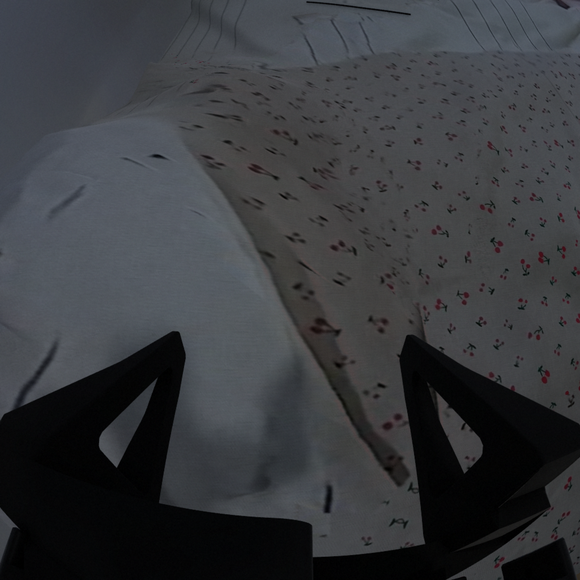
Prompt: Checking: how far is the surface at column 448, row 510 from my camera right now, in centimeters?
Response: Maybe 6.4 cm.

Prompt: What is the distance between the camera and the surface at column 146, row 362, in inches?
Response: About 3.3 in.

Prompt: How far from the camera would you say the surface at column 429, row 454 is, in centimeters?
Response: 8.6 cm from the camera.

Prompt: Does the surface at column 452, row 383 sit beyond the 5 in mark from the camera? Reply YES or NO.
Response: NO

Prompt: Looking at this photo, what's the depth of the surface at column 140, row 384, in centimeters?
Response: 8.1 cm.

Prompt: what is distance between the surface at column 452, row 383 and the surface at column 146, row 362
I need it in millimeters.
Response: Around 92 mm.

